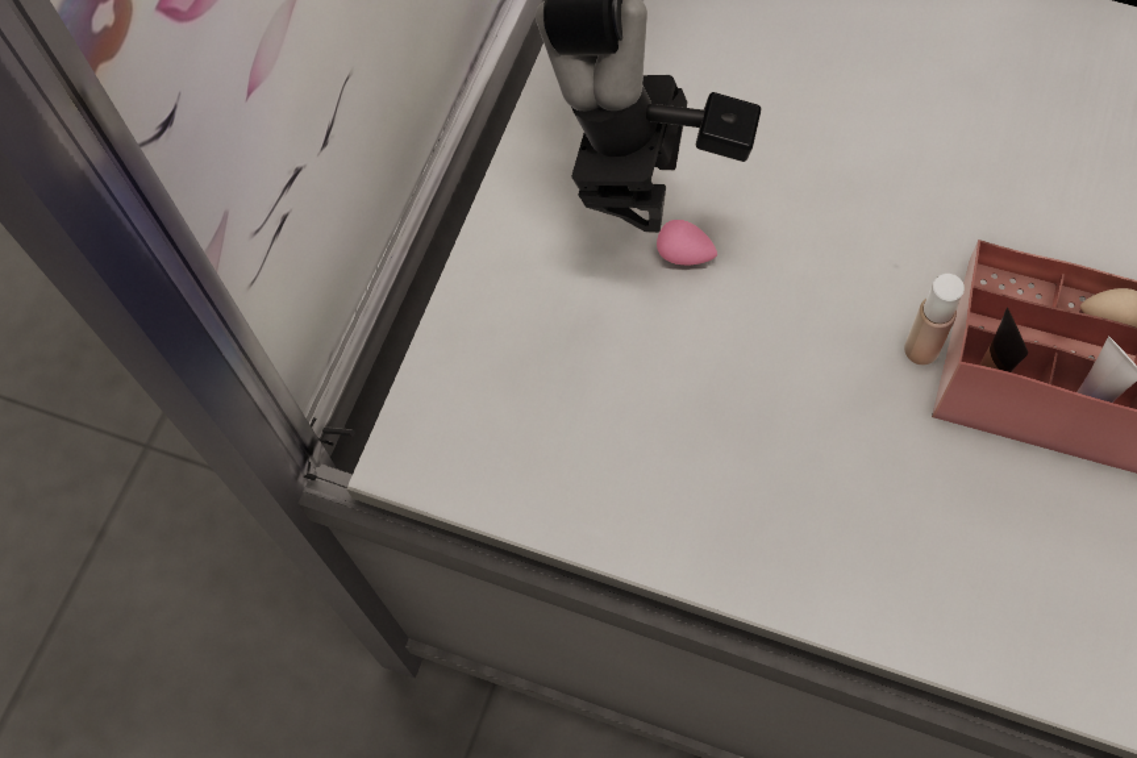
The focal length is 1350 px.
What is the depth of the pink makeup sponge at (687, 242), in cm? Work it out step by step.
Real size: about 5.0 cm
Edge pixels: (656, 242), (713, 242)
Apparent size = 713 - 656 = 57 px
Distance = focal length * real size / apparent size = 1350 * 5.0 / 57 = 118.4 cm
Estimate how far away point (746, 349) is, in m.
1.181
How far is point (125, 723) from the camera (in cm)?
178.3
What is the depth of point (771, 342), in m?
1.183
